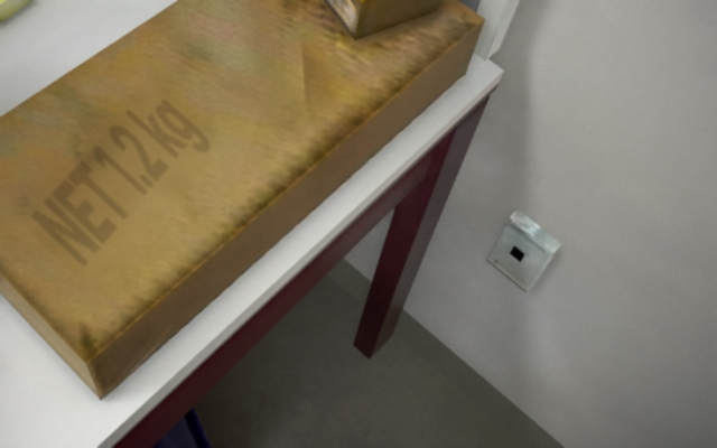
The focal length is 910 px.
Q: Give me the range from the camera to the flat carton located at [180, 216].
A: 65.3 cm
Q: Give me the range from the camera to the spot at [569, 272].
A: 105.6 cm
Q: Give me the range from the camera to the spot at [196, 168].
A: 67.3 cm
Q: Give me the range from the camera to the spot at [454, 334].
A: 136.9 cm
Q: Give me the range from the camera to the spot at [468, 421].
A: 146.3 cm
